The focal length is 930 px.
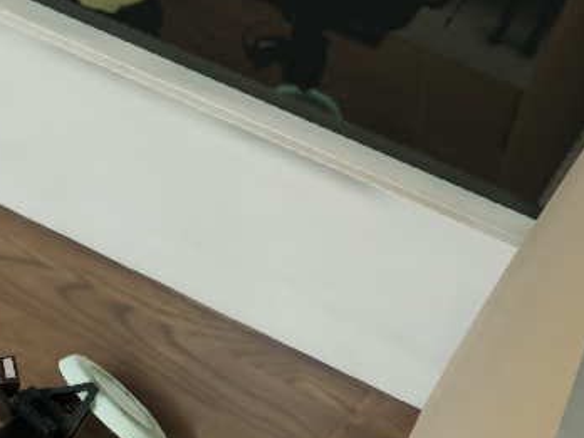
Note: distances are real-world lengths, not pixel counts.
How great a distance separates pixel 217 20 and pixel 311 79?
0.134 m

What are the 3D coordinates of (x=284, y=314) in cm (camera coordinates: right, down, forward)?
(-1.2, 14.2, 137.8)

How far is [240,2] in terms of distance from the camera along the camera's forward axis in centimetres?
110.0

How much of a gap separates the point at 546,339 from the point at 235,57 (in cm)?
64.7

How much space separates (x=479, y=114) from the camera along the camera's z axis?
1075 millimetres

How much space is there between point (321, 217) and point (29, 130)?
455 millimetres

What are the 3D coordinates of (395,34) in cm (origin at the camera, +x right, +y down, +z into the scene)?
(11.3, -20.4, 105.0)

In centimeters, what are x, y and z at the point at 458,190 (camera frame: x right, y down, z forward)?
(20.0, -3.4, 114.6)

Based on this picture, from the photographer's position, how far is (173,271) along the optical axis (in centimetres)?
141.4

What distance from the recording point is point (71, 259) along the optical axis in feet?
4.714

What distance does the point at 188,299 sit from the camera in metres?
1.436

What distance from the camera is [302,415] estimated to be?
4.404ft

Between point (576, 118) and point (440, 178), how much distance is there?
0.600ft

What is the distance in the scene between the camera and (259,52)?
113.6 cm

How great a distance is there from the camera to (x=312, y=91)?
1.142 m

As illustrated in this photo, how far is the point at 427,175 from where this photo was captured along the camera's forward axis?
1.152m

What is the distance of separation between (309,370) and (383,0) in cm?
59.7
